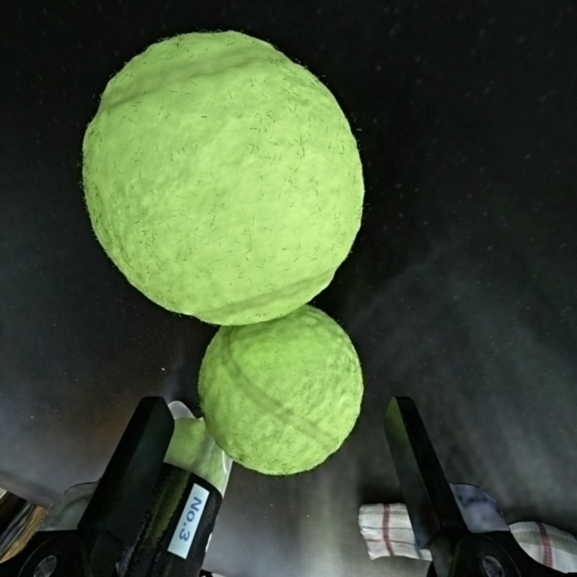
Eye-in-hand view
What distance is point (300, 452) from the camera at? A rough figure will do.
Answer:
8 cm
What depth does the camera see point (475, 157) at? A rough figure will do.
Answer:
8 cm
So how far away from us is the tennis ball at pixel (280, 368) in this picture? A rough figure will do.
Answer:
8 cm
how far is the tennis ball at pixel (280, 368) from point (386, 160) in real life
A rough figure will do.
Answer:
8 cm
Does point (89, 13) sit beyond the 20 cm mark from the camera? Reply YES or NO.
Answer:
NO
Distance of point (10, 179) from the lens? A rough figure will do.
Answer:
12 cm
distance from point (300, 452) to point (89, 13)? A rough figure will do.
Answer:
15 cm
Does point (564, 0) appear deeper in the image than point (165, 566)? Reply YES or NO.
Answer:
NO
